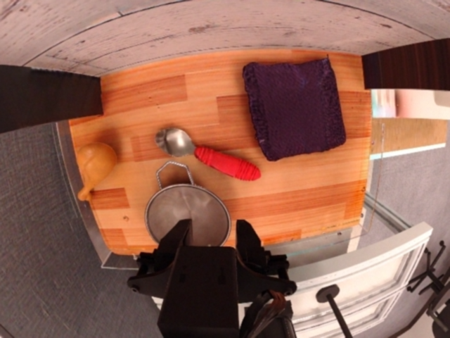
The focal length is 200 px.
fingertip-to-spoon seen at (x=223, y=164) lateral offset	right by 0.8 centimeters
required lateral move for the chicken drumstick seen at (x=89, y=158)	left
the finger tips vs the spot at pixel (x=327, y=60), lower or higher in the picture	lower
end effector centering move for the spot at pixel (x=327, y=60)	right by 12.4 centimeters / up by 15.7 centimeters
